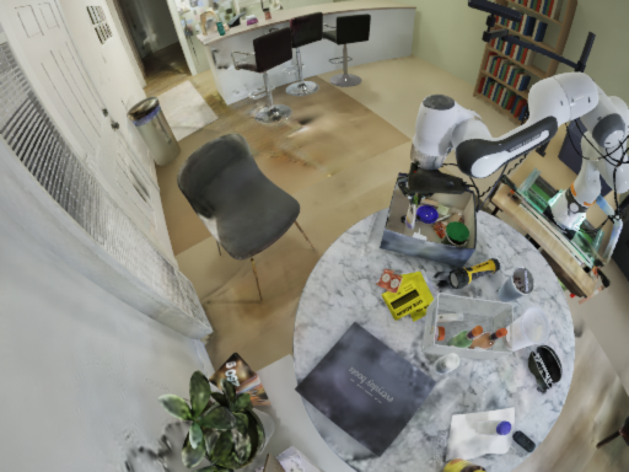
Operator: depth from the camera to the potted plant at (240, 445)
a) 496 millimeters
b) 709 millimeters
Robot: a
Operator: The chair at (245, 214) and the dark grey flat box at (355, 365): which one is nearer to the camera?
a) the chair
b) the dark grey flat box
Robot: b
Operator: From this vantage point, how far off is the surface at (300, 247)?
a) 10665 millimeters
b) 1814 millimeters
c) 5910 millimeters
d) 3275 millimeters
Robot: b
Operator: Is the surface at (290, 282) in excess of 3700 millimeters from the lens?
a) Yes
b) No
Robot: b
